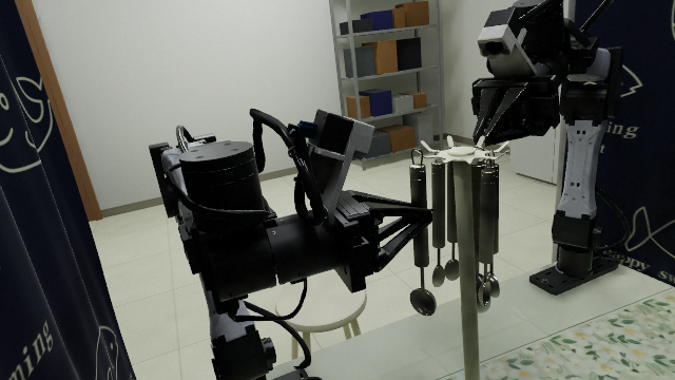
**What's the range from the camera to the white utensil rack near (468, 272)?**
Around 0.478 m

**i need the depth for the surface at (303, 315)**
Around 1.344 m

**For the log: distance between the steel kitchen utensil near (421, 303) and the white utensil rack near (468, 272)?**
Around 0.075 m

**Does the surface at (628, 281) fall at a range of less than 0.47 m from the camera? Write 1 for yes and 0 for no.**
0

